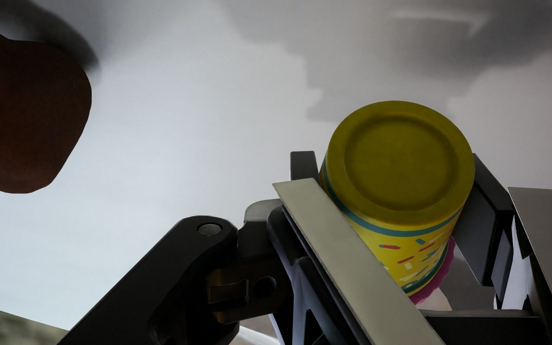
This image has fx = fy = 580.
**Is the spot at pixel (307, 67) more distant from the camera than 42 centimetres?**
No

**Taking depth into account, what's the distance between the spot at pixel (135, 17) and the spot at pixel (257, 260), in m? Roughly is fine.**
Approx. 0.10 metres

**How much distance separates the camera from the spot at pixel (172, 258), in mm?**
Approx. 112 millimetres

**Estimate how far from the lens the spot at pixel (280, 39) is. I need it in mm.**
Approx. 184 millimetres

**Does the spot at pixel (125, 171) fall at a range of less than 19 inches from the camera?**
Yes

